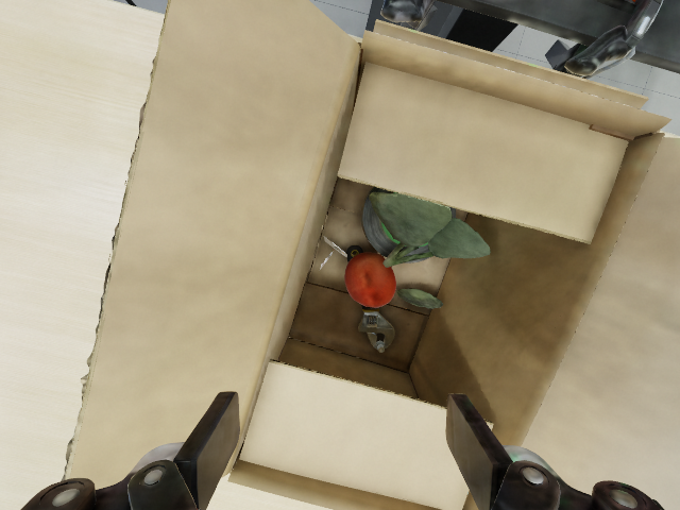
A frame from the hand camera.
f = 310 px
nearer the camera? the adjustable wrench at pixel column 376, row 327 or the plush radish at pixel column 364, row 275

the plush radish

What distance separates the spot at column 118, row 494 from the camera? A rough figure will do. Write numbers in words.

eight centimetres

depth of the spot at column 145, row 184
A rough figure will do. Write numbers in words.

fifteen centimetres

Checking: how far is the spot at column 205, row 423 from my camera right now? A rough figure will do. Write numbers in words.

eleven centimetres

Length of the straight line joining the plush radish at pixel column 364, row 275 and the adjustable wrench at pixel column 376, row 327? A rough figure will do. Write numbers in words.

twelve centimetres

